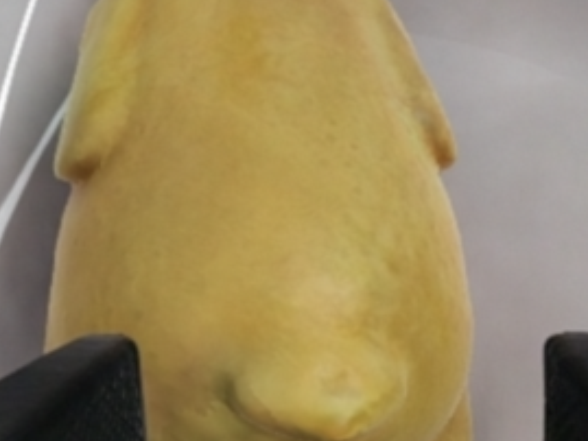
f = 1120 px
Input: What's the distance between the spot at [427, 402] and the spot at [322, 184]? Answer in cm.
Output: Around 4 cm.
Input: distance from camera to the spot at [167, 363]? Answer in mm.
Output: Maybe 189 mm.
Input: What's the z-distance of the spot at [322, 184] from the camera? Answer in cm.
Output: Its depth is about 20 cm.
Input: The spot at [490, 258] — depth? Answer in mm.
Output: I'd say 273 mm.
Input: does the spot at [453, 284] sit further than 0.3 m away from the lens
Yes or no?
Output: no
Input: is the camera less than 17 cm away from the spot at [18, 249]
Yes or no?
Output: no
